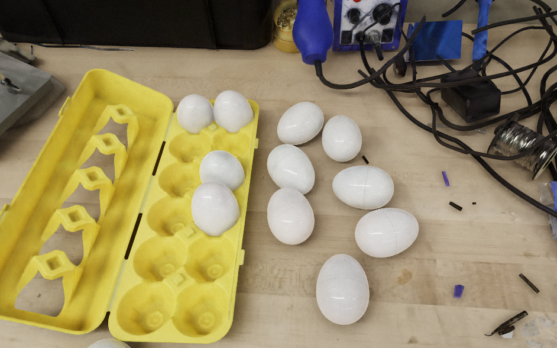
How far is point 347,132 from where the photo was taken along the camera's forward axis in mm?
450

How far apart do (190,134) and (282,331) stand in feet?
0.814

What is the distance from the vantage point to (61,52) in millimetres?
660

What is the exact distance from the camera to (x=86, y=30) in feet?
2.120

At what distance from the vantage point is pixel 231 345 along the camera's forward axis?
0.350 m

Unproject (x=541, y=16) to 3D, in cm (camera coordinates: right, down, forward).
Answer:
(36.8, -22.1, 57.3)

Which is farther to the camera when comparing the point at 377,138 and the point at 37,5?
the point at 37,5

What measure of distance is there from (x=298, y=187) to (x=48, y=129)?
34.6 cm

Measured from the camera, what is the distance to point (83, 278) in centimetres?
38.4

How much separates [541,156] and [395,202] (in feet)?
0.506

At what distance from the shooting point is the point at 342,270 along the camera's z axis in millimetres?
343

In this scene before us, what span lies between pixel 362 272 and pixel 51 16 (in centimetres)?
59.8

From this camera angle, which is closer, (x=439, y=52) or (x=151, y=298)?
(x=151, y=298)

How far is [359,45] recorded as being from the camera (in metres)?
0.609

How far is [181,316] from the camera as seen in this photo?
35.2 cm

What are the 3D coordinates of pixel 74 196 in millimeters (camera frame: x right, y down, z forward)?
(-228, 25, 467)

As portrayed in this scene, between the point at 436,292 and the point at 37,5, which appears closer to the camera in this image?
the point at 436,292
